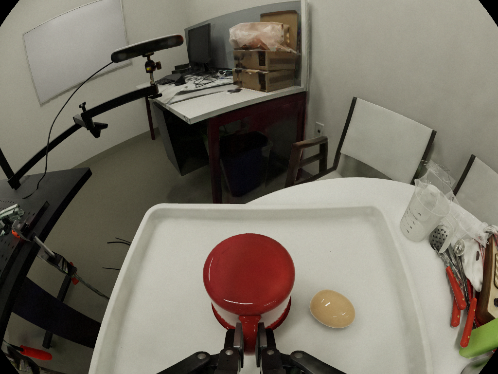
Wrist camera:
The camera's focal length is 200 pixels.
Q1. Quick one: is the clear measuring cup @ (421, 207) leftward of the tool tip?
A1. no

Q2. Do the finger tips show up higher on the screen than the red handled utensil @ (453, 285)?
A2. no

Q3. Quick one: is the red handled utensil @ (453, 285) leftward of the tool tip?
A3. no

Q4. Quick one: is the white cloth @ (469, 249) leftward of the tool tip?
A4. no

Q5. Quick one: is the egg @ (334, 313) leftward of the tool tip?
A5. no

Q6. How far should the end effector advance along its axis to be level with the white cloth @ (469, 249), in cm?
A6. 7.4 cm

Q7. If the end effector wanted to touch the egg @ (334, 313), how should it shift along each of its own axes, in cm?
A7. right 9.8 cm, down 2.0 cm, forward 4.6 cm

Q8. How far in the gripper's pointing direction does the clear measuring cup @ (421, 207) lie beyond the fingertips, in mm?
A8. 95 mm

